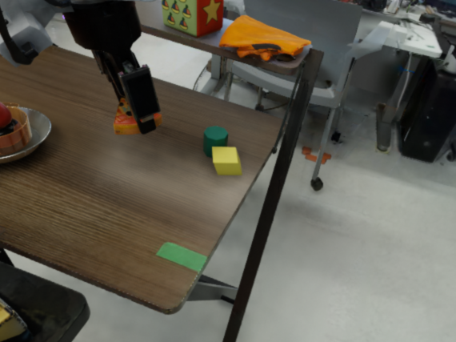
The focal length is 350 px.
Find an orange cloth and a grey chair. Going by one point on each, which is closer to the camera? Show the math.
Orange cloth: pixel (270, 40), depth ≈ 59.5 cm
Grey chair: pixel (282, 3), depth ≈ 118.0 cm
Compare the depths: 59.5 < 118.0
Closer to the camera: orange cloth
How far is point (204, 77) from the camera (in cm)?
225.3
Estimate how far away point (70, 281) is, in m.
1.118
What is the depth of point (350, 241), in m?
1.436
